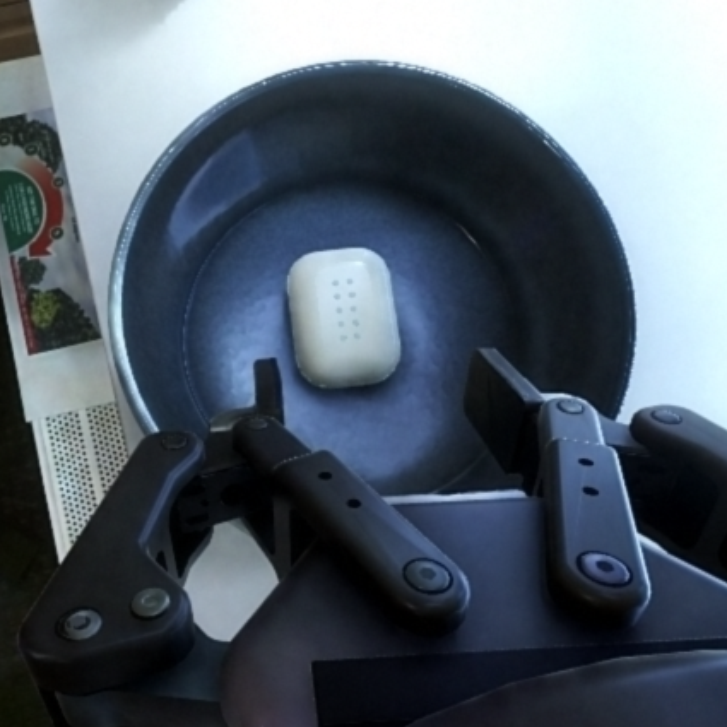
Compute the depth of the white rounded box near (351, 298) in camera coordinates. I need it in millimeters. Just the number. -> 234
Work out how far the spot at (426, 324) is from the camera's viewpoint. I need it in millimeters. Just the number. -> 254
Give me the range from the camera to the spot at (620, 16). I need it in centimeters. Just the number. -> 32.7
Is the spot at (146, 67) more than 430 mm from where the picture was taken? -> No.
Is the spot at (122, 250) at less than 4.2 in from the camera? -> No.
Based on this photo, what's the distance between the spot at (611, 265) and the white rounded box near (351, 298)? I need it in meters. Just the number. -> 0.094
